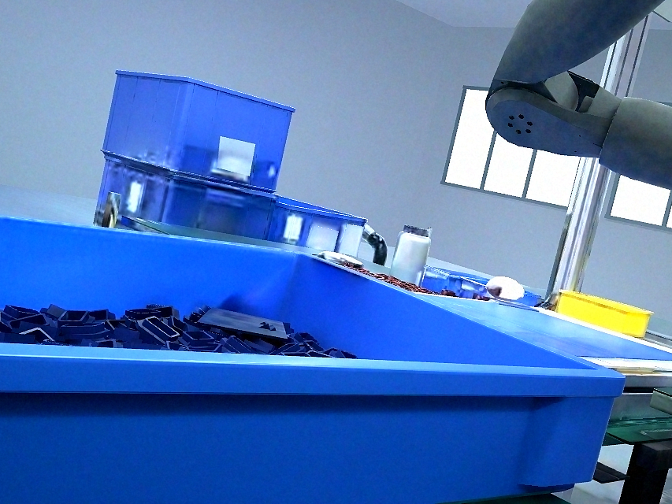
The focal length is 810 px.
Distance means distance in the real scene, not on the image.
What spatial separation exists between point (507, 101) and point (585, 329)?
55.0 cm

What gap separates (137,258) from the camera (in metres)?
0.668

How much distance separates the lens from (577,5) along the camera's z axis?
2.981 ft

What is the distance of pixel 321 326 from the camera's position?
0.718 metres

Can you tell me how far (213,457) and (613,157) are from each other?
0.868 metres

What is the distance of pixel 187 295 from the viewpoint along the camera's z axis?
70.1 centimetres

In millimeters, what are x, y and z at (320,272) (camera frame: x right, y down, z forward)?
(-14, 19, 730)

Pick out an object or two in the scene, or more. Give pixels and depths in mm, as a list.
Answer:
- dark rectangular plate (233,325): 635 mm

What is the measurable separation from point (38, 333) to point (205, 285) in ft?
0.695

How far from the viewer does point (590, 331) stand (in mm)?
1437

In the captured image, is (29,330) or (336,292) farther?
(336,292)

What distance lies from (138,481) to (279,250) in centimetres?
44.2

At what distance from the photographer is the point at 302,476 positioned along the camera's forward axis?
36.4cm

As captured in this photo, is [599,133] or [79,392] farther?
[599,133]

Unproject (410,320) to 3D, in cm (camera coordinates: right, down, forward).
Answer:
(5.8, 5.3, 63.1)

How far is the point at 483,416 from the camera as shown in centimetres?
43.3

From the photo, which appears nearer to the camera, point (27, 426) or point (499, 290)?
point (27, 426)

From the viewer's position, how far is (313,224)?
238.9cm
